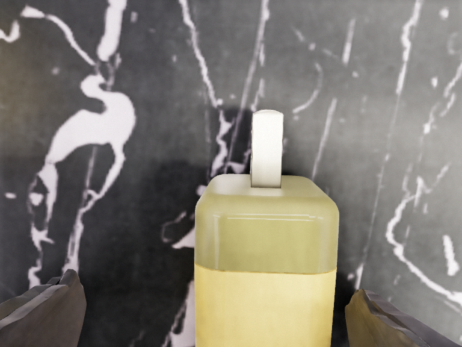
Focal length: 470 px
Prompt: Distance from the jaw tips to point (18, 168) along the approach axis? Roughly is fine. Tell me briefly.
Response: 3cm along the approach axis.

Prompt: Relative to the hand, does point (154, 257) fall on the left or right? Tell me briefly.
Response: For point (154, 257), it's left.

Prompt: What's the range from the camera to point (154, 257)? Roughly is fine. Tell me briefly.
Response: Somewhere near 13cm.

Prompt: You're trying to reach point (167, 11). Move left or right? Tell me briefly.
Response: Left, judging by the image.

Prompt: how much left or right till im lined up with point (18, 168)
Roughly is fine. Tell me briefly.
Response: Best guess: 5cm left.

